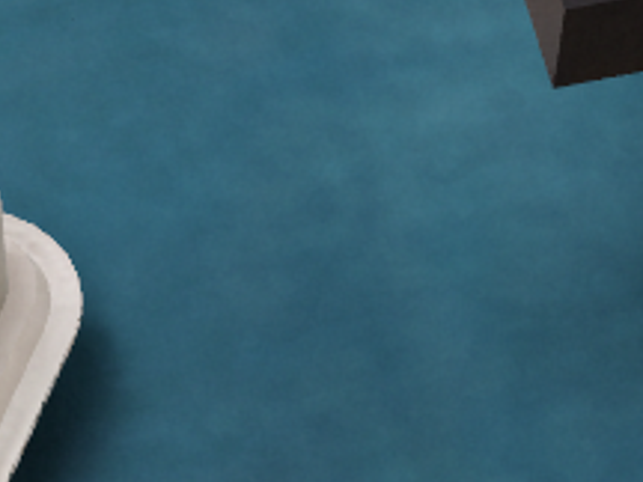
* **lens-to-point (328, 4) distance (centimeters):** 94.2
* **camera range to point (567, 456) (centimeters):** 84.1
* **point (275, 346) to point (418, 31) dist (centimeters):** 10.4
* **Distance (point (328, 4), point (507, 209)) (centimeters):** 8.1
* **camera depth of point (590, 474) (centimeters):** 83.7
